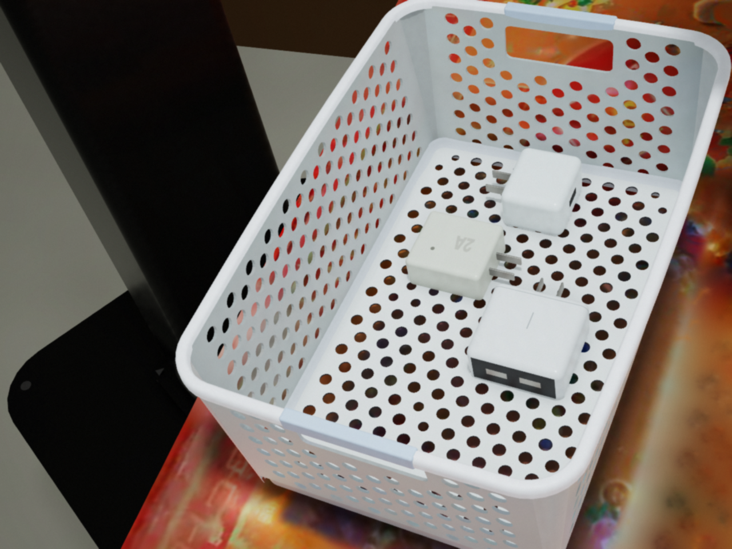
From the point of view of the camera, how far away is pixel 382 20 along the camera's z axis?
0.684 m

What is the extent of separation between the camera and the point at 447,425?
2.058ft

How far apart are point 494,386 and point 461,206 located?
14.4 centimetres

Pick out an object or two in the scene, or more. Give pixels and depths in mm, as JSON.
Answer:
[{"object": "white perforated plastic basket", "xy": [543, 513], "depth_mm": 496}, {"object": "large white charger", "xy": [545, 351], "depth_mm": 615}]

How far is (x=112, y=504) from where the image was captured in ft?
3.639

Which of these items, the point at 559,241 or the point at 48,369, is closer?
the point at 559,241

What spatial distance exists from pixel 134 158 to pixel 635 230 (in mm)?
358

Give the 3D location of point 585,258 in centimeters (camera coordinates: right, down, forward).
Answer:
(13.6, -1.0, 68.4)

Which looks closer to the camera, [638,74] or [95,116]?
[638,74]

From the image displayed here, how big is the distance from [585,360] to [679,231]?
119 millimetres

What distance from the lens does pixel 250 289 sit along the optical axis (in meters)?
0.597

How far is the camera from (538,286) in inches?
25.88

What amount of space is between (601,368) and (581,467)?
16.7 centimetres

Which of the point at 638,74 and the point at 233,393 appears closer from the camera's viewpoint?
the point at 233,393

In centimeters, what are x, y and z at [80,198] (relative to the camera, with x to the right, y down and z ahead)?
(-24.0, -6.4, 93.0)

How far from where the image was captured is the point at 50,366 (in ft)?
4.047

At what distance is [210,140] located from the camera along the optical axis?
83.8 cm

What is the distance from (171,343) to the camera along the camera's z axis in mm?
1023
